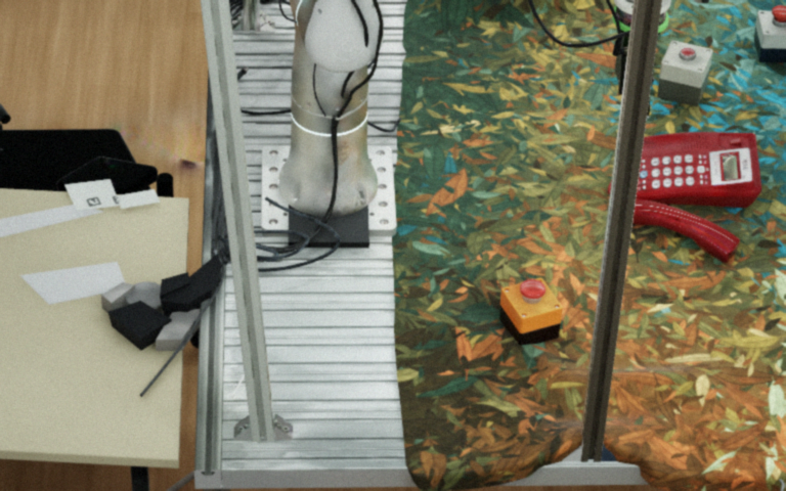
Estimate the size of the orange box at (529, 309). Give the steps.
Actual span ≈ 10.0 cm
Endpoints: (522, 282), (539, 342)
Span in pixels = √((539 - 522)² + (342 - 282)²) = 62 px
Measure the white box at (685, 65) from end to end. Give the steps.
Actual span ≈ 10.6 cm
Endpoints: (677, 102), (691, 44)
Span in pixels = √((691 - 677)² + (102 - 44)²) = 60 px
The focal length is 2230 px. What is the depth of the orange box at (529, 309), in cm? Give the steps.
Distance = focal length × actual span / span in pixels = 2230 × 10.0 / 62 = 359.7 cm
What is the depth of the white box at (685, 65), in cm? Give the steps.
Distance = focal length × actual span / span in pixels = 2230 × 10.6 / 60 = 394.0 cm
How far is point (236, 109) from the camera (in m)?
2.88
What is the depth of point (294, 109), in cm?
356.0
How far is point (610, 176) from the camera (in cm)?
376.3
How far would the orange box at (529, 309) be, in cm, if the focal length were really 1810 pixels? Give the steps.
Distance = focal length × actual span / span in pixels = 1810 × 10.0 / 62 = 291.9 cm
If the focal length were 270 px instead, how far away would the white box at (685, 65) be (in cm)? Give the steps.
Distance = focal length × actual span / span in pixels = 270 × 10.6 / 60 = 47.7 cm
